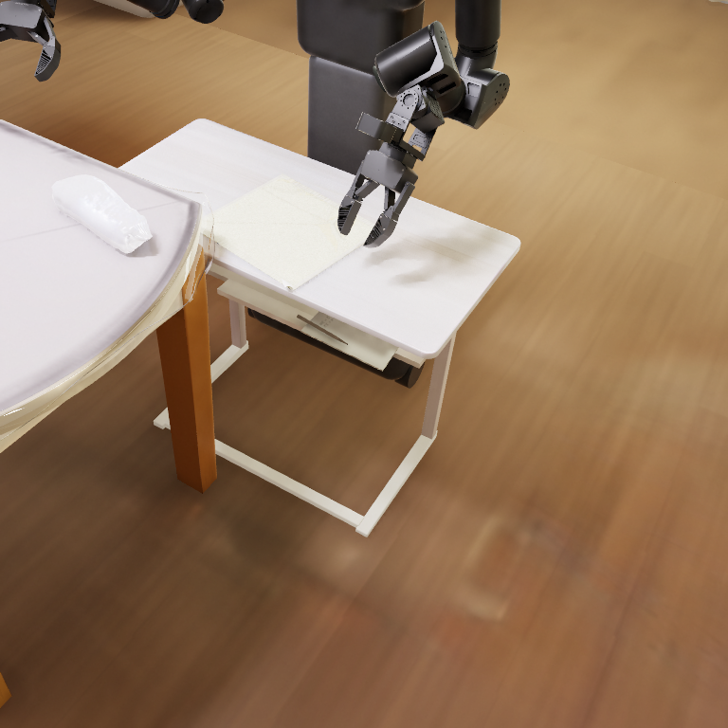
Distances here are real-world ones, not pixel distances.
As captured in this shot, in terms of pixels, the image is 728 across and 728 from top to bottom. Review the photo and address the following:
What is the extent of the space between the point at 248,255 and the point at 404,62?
16.77 inches

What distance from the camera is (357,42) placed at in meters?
1.556

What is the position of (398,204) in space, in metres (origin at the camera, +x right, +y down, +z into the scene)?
(0.057, -0.265, 1.340)

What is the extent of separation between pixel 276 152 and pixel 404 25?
1.228 ft

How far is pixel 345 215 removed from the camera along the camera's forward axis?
1385 millimetres

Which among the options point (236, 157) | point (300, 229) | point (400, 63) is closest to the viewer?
point (400, 63)

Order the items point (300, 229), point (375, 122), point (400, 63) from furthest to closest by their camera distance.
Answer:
point (300, 229) → point (400, 63) → point (375, 122)

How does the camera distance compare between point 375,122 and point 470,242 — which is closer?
point 375,122

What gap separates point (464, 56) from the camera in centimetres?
154.1

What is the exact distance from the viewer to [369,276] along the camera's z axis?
144.2cm

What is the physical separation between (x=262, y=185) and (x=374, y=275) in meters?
0.345

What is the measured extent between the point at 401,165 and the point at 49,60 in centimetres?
68.8

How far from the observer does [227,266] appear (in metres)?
1.446

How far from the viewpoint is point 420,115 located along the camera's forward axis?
4.331ft

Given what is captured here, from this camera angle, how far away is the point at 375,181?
134.5cm

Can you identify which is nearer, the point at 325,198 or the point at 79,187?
the point at 79,187

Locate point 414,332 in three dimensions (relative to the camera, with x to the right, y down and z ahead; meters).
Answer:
(0.084, -0.053, 1.346)

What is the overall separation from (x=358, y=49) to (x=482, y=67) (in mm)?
240

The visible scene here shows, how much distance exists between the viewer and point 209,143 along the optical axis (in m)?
1.720

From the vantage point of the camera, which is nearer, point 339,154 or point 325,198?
point 325,198

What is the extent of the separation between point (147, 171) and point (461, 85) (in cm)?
64.4

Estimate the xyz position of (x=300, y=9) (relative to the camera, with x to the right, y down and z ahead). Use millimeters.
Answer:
(-123, -689, 1575)

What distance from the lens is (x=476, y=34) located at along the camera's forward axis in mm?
1487
